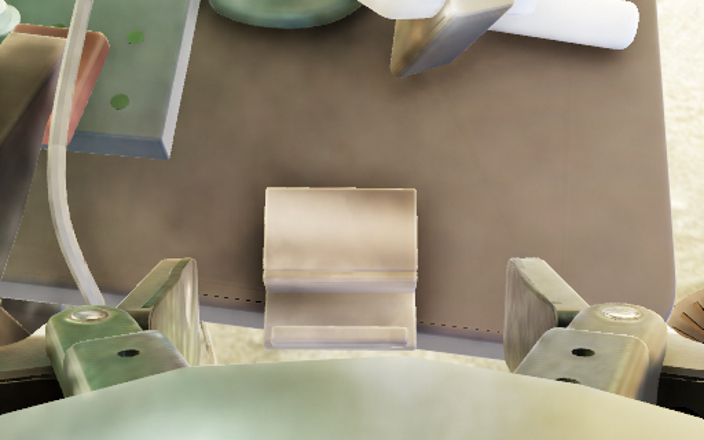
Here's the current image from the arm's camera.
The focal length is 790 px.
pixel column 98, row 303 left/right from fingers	left by 0.07 m
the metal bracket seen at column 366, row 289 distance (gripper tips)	0.06 m
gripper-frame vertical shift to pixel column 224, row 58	up by 0.05 m
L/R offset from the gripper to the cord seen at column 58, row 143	left by 0.08 m
